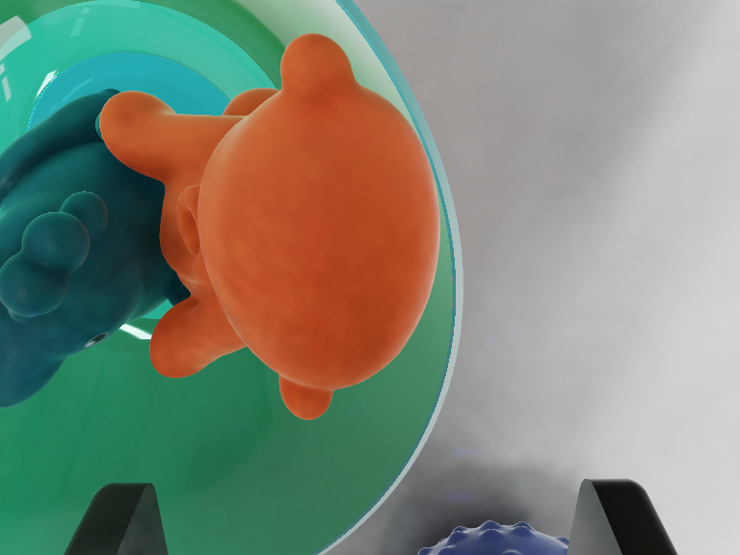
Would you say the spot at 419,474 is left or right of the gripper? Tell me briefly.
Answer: The spot at 419,474? right.
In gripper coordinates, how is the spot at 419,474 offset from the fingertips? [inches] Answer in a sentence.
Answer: In the end effector's frame, the offset from the fingertips to the spot at 419,474 is 0.7 inches to the right, 4.0 inches down and 4.6 inches forward.
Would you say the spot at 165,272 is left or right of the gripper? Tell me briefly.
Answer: The spot at 165,272? left.
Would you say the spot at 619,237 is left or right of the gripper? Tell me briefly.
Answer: The spot at 619,237? right.
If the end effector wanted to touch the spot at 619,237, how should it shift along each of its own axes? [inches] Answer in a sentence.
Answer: The TCP reaches the spot at 619,237 after a tool-frame translation of 2.9 inches to the right, 0.5 inches down and 4.7 inches forward.
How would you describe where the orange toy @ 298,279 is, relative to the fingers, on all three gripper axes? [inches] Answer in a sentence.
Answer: The fingertips need to go 0.4 inches to the left, 1.0 inches up and 0.7 inches forward.
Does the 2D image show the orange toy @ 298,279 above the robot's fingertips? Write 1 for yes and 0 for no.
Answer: 1.
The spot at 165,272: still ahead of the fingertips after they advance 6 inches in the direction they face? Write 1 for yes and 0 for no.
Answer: 0
